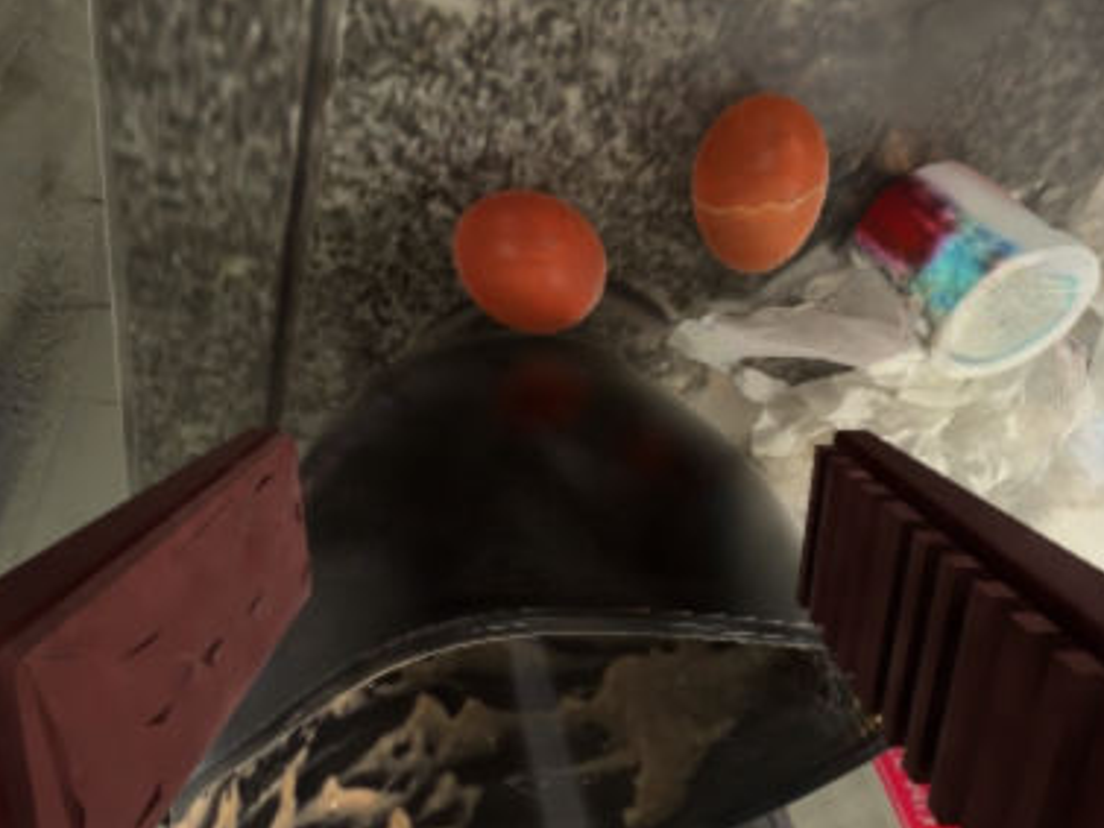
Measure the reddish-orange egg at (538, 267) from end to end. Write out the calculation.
Actual span ≈ 5.0 cm
Opposite edges: (474, 203), (583, 312)
Apparent span = √((583 - 474)² + (312 - 203)²) = 154 px
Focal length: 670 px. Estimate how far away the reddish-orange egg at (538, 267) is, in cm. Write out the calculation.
Distance from the camera = focal length · actual span / apparent span = 670 · 5.0 / 154 = 21.8 cm
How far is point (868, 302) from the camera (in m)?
0.252
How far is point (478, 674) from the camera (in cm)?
33.3
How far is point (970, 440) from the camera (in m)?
0.321
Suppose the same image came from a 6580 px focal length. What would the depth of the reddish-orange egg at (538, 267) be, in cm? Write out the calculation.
Distance from the camera = focal length · actual span / apparent span = 6580 · 5.0 / 154 = 213.6 cm
